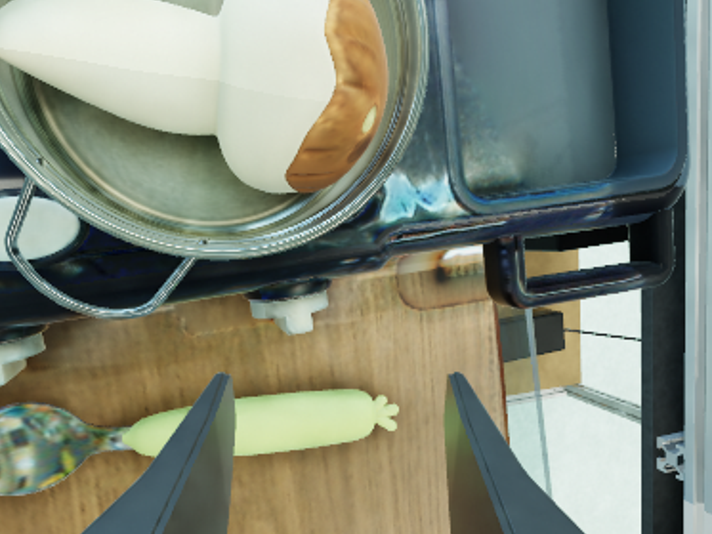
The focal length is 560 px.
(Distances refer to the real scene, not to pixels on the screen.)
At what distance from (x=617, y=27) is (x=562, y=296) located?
0.117 meters

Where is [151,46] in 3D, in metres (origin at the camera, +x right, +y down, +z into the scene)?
(-0.042, -0.045, 0.119)

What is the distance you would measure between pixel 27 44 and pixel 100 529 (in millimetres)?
94

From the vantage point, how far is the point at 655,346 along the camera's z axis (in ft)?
1.055

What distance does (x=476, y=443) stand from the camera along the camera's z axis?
0.087 m

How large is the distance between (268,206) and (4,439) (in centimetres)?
12.4

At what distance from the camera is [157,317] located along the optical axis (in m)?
0.205

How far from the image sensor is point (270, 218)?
0.154m

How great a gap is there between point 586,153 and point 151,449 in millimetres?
209

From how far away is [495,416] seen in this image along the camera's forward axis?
0.250m

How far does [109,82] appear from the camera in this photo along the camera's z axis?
0.121 metres

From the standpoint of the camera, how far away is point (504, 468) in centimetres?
8.1

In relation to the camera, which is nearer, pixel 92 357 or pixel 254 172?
pixel 254 172

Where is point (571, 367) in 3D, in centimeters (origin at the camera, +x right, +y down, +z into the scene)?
(34.5, 16.2, 88.6)

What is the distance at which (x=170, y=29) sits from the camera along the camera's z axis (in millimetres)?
120

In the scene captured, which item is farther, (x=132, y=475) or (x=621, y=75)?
(x=621, y=75)

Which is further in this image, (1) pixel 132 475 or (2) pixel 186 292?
(1) pixel 132 475
